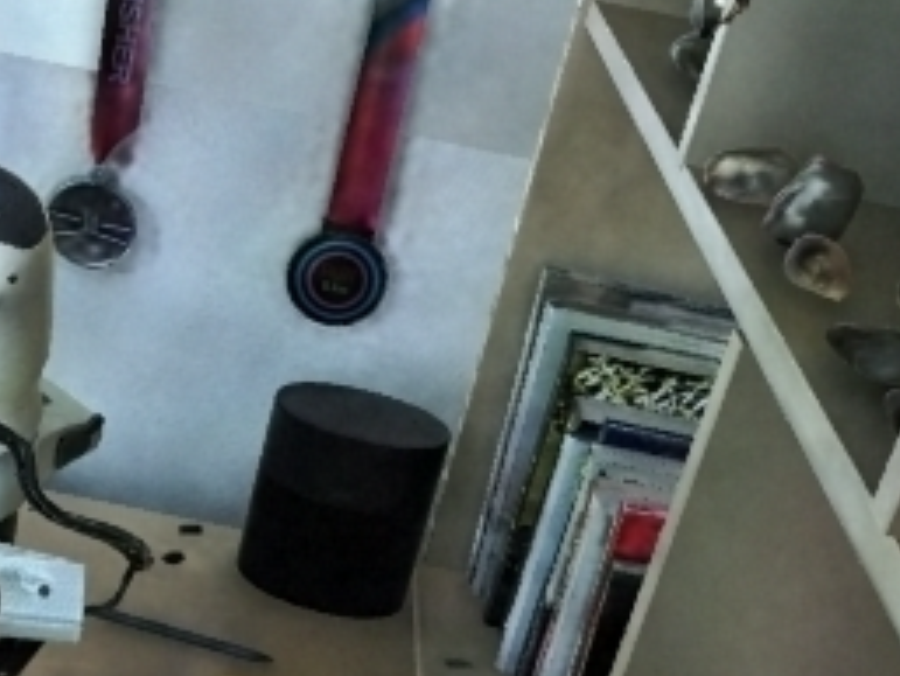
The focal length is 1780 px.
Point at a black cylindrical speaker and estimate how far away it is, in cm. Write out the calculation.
Position in the image: (348, 467)
Edges: (315, 608), (369, 392)
Apparent size = √((369 - 315)² + (608 - 392)²) = 223 px
Actual size ≈ 17.6 cm
Distance from the camera = focal length × actual size / apparent size = 1780 × 17.6 / 223 = 140.5 cm
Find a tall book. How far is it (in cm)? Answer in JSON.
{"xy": [611, 295], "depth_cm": 133.2}
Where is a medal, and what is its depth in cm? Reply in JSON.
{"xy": [344, 285], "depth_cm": 149.1}
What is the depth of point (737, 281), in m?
0.775
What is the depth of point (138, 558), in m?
0.869
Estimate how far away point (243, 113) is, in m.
1.436
